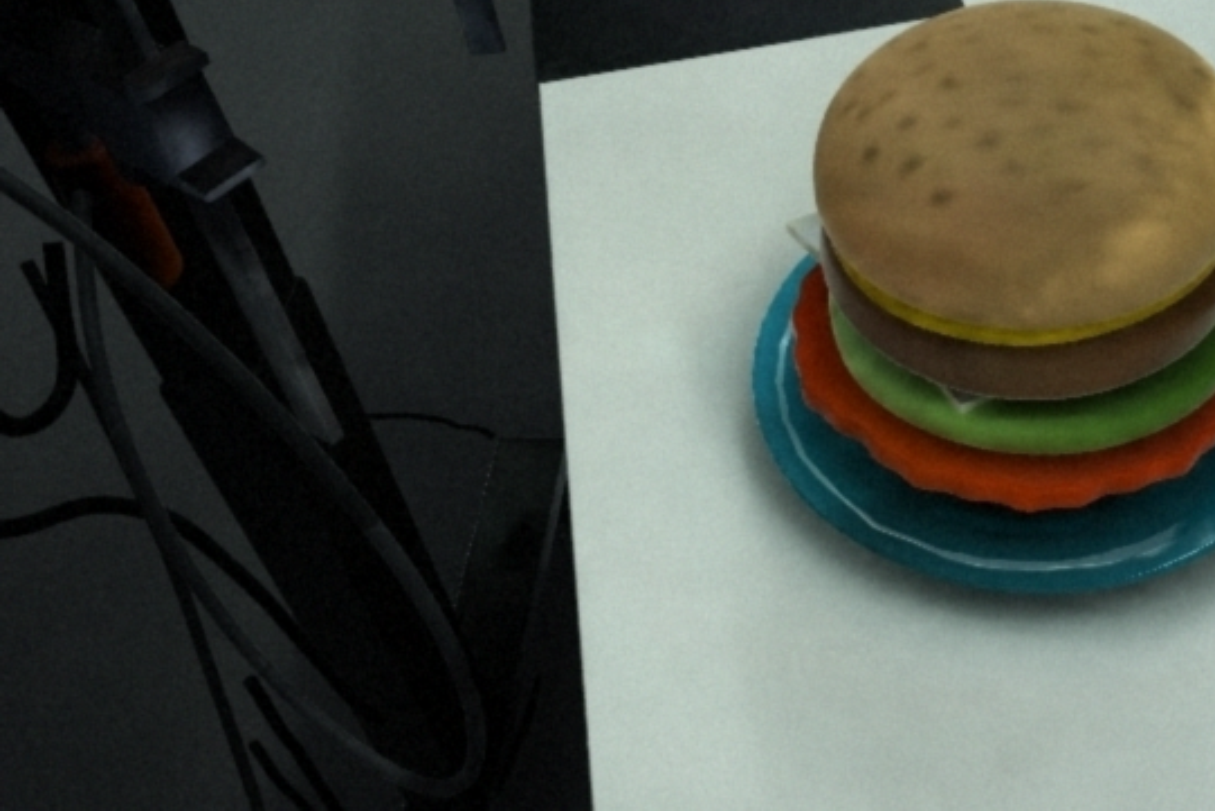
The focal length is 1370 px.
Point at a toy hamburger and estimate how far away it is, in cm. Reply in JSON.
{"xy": [1052, 277], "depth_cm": 18.6}
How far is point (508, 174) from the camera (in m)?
1.591
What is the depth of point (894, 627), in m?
0.221
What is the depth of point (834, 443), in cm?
23.8
